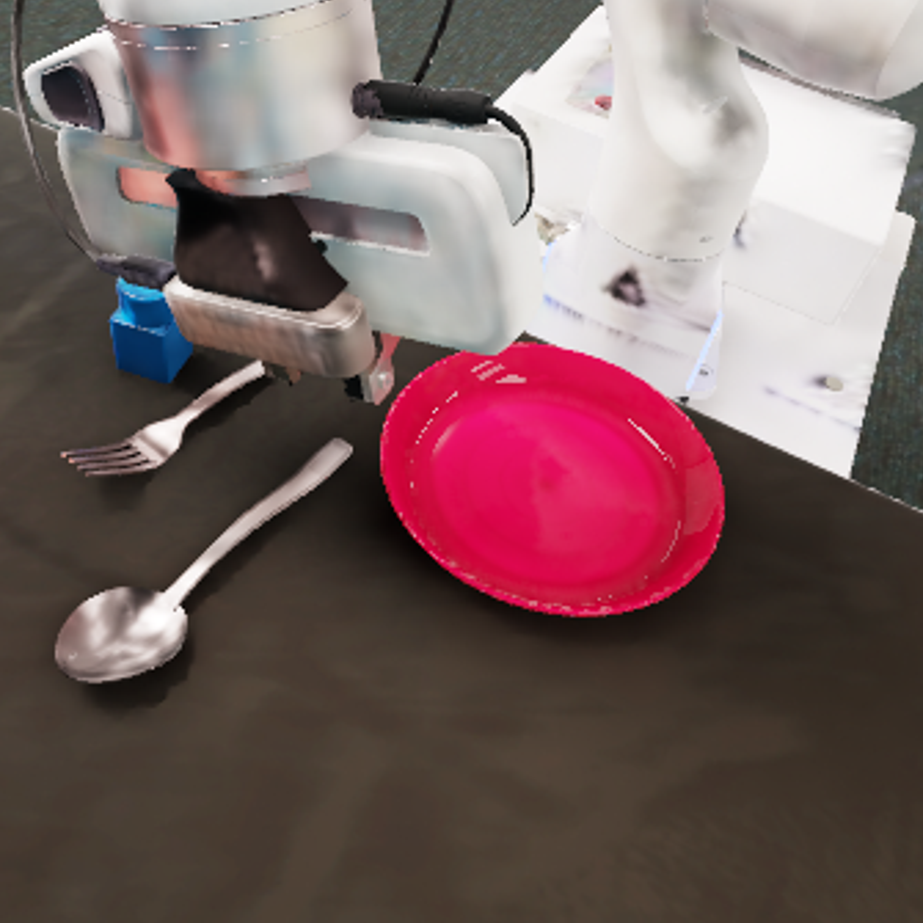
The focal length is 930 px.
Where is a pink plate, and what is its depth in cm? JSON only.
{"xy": [461, 444], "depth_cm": 51.7}
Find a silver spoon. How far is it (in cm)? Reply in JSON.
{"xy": [86, 646], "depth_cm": 40.0}
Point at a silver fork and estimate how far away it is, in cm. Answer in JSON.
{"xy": [152, 450], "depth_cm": 48.2}
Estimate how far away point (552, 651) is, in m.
0.44
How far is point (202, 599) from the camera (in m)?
0.43
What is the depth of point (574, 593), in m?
0.46
